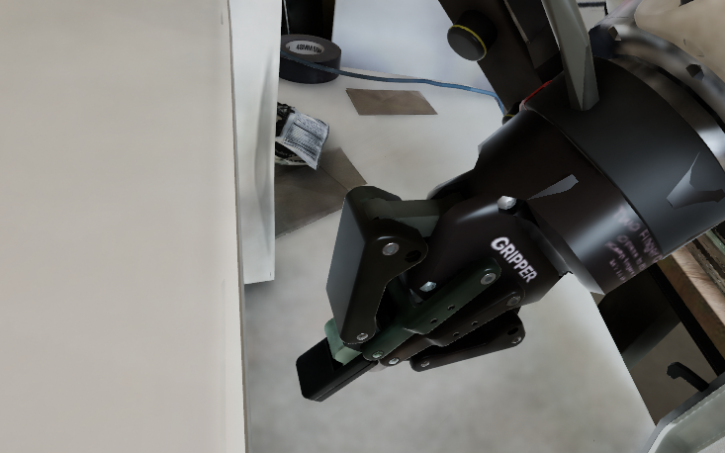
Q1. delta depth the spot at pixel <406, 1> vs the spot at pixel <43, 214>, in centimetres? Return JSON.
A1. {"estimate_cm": 133.1}

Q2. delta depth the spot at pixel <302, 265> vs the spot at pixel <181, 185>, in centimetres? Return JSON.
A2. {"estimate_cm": 40.2}

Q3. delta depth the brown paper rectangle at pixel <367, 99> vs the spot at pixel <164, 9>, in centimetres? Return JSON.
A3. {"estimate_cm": 65.5}

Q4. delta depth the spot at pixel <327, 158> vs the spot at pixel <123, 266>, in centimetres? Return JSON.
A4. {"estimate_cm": 60.0}

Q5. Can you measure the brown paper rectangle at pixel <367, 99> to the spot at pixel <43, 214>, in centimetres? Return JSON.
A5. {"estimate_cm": 81.7}

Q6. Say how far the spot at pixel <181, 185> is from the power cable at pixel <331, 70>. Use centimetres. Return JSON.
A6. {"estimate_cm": 79.8}

